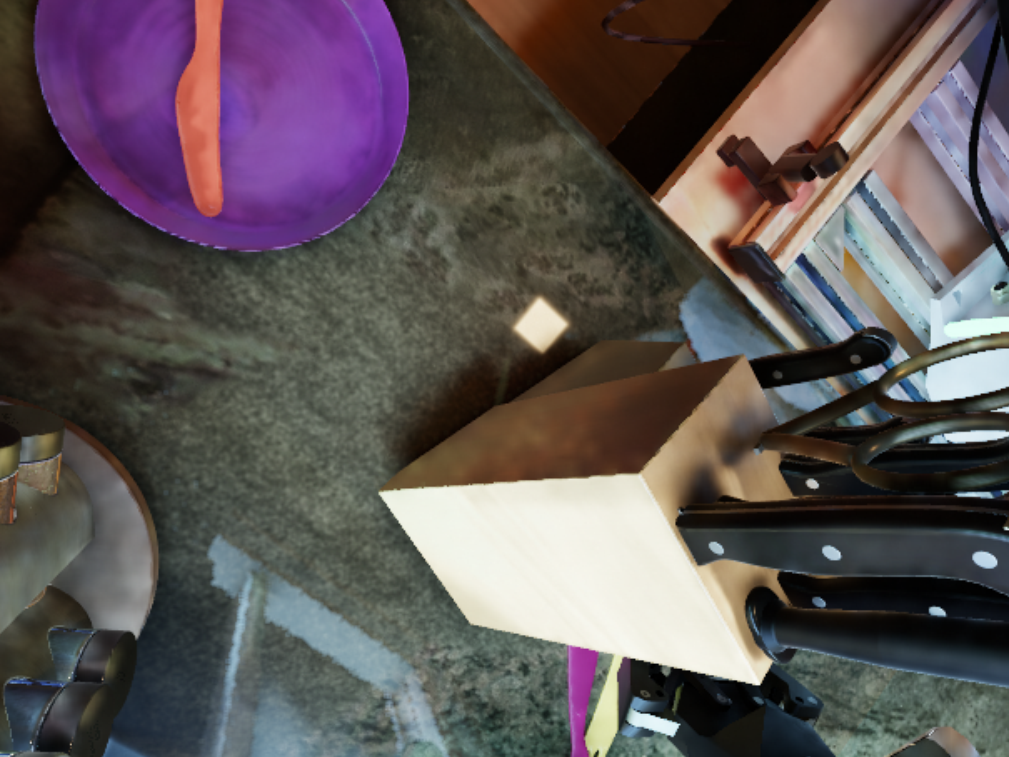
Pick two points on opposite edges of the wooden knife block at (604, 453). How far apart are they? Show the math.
Actual size ≈ 18.0 cm
Edge pixels: (565, 643), (629, 340)
Apparent size = sqrt((629 - 565)^2 + (643 - 340)^2) = 310 px
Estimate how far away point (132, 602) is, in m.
0.39
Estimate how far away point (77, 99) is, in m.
0.37
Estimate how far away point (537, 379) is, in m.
0.48
